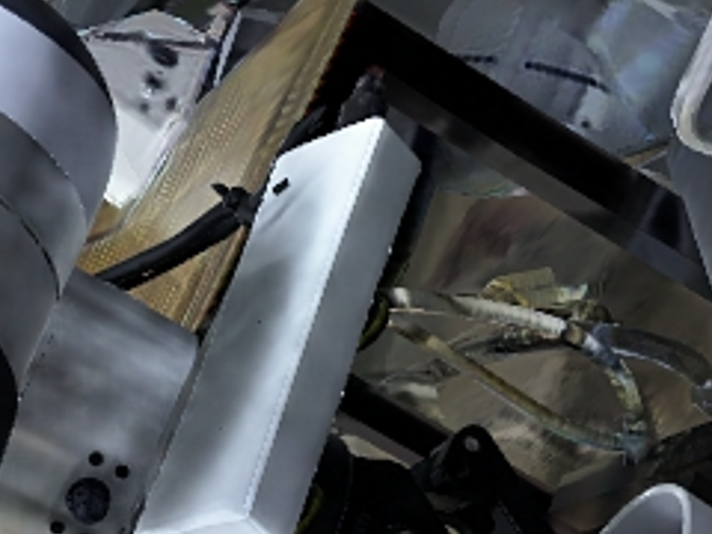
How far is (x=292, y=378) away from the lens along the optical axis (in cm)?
67.3

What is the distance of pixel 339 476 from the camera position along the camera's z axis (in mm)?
745

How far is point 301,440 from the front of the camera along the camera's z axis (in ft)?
2.198

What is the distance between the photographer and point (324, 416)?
2.229ft

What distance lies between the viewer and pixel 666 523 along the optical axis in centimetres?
84.0

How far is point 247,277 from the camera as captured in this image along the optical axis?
0.716 m

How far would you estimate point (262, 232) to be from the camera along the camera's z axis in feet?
2.381

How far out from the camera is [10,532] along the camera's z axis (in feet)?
2.346

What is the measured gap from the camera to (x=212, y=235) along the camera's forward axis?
2.727 feet

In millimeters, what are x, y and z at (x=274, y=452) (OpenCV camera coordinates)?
(-20, 45, 660)
